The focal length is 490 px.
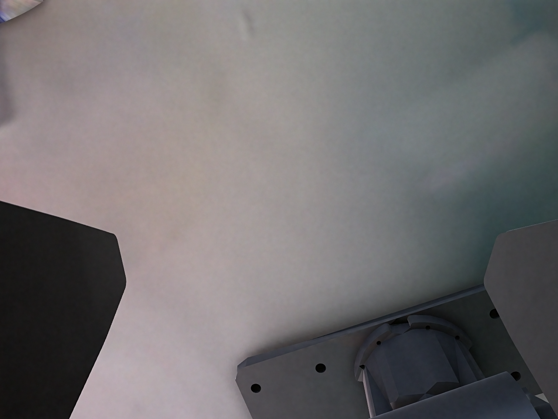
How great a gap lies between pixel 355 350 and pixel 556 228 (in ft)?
0.725

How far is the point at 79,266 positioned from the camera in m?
0.070

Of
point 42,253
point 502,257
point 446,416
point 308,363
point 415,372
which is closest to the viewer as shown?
point 42,253

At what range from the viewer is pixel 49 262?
0.062 meters

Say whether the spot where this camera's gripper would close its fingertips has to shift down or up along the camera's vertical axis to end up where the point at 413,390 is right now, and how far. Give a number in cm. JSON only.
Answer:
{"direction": "down", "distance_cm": 7.1}

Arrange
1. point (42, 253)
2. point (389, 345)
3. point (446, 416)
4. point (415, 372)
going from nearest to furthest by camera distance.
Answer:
point (42, 253)
point (446, 416)
point (415, 372)
point (389, 345)

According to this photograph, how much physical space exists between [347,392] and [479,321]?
84 millimetres

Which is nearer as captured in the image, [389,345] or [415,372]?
[415,372]

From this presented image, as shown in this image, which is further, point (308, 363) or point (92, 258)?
point (308, 363)

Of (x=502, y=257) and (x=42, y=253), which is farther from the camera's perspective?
(x=502, y=257)

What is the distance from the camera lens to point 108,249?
0.082m

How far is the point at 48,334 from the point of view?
6.2cm

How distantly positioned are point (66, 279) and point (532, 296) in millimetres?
68

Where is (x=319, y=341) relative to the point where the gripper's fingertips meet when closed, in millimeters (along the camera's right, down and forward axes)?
(18, 66, 188)

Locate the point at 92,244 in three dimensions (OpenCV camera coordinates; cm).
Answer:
(-2.8, 0.5, 7.5)

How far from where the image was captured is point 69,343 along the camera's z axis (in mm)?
68

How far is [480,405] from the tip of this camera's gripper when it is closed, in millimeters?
109

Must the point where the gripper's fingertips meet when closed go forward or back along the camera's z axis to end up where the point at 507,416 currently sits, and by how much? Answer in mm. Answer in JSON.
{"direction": "forward", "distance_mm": 64}

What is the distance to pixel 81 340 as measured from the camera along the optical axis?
71mm

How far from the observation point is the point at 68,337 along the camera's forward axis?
0.067 metres

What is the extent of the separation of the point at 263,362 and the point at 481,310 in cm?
12.4

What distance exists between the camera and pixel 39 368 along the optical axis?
2.37 inches

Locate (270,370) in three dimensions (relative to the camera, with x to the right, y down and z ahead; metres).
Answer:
(-0.005, 0.092, 0.281)

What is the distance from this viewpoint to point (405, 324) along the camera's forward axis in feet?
0.880

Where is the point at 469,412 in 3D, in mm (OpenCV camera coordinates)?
(62, 66, 160)

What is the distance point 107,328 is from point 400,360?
19.1 centimetres

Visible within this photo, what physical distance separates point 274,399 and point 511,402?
15.9 cm
